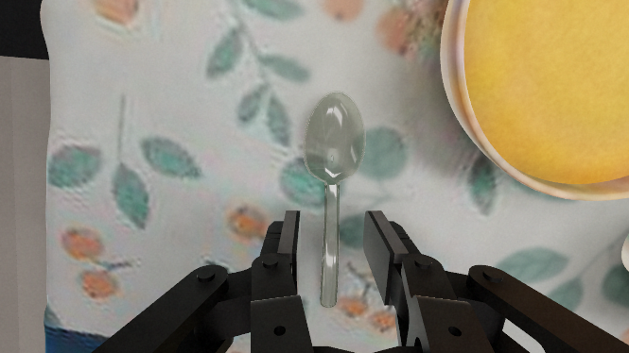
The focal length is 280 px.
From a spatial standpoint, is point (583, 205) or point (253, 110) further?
point (583, 205)

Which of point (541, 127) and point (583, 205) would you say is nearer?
point (541, 127)

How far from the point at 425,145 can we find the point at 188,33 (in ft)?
0.422

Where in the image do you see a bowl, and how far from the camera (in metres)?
(463, 112), 0.094 metres

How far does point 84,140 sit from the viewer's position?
141 millimetres

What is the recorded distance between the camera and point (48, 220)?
0.155m

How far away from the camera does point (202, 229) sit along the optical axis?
160 mm

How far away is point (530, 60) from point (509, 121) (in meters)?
0.020

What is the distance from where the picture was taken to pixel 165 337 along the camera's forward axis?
0.204ft

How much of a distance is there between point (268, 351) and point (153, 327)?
0.031 metres

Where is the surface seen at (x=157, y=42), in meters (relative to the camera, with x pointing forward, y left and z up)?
(0.128, 0.074, 0.063)

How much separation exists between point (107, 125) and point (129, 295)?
0.108 meters

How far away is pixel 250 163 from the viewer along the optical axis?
0.486ft

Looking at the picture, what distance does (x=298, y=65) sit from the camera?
13.3cm

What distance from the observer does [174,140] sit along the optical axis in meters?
0.143

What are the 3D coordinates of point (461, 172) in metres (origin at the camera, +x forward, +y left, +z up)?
(0.154, -0.079, 0.002)

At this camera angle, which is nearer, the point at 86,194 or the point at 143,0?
the point at 143,0

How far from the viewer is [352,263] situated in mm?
171
